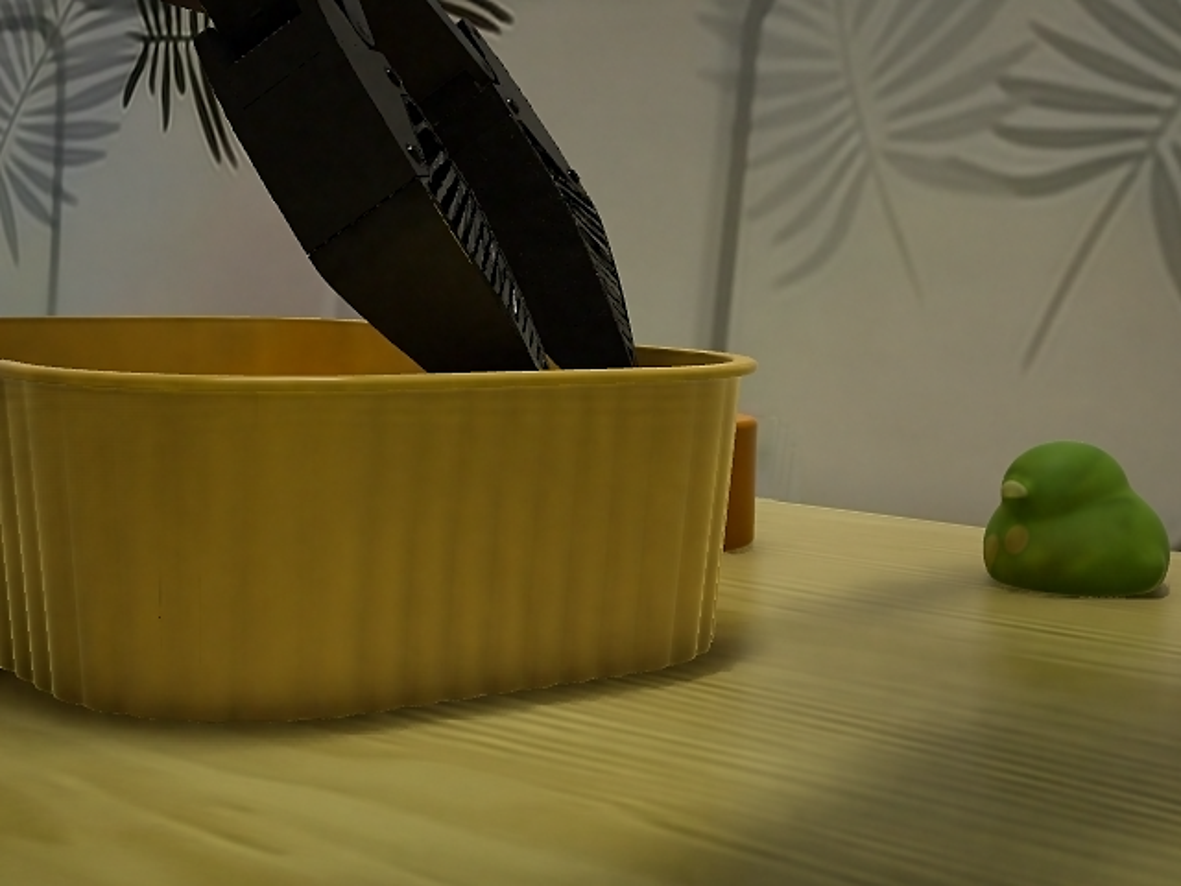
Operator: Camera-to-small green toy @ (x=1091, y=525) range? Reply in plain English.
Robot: About 46.8 cm from the camera.
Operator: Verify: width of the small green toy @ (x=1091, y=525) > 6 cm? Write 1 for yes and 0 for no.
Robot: 0
